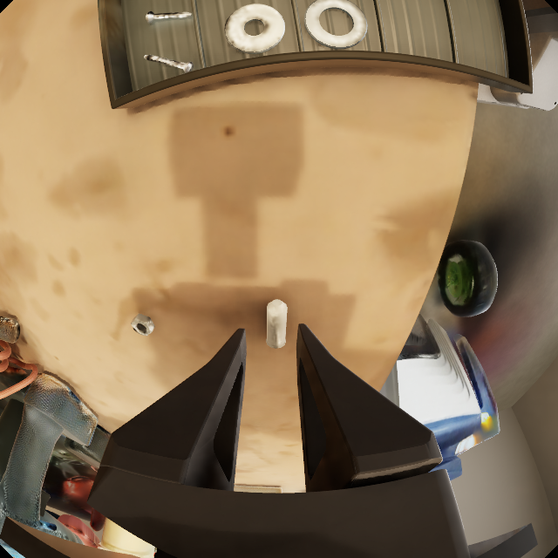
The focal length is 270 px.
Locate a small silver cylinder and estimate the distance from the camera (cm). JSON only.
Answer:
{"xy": [277, 339], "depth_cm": 12.4}

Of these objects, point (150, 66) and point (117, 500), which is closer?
point (117, 500)

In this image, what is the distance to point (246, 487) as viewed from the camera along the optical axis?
350mm

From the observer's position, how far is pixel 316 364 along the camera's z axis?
7.4 cm

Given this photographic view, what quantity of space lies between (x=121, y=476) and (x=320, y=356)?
0.063 metres

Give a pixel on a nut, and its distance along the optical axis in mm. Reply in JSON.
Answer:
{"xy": [140, 318], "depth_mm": 126}

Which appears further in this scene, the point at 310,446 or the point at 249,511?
the point at 310,446

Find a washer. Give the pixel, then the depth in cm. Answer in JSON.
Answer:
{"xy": [265, 41], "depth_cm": 5.9}

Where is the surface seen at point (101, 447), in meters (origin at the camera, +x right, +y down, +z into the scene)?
(-0.212, 0.201, 0.222)

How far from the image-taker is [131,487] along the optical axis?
32 mm

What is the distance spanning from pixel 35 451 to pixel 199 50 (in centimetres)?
30.0

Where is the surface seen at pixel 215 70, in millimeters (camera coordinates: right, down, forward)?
(-18, -58, 57)

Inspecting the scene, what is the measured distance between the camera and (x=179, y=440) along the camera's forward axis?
0.142ft

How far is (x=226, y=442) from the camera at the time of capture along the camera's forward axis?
84 millimetres

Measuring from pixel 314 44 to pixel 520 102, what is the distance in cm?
83.5

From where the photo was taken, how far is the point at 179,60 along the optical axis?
0.062 meters

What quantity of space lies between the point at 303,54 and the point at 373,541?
0.109m

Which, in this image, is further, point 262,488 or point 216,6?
point 262,488

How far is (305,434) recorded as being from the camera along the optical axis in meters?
0.085

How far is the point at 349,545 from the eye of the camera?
26 millimetres
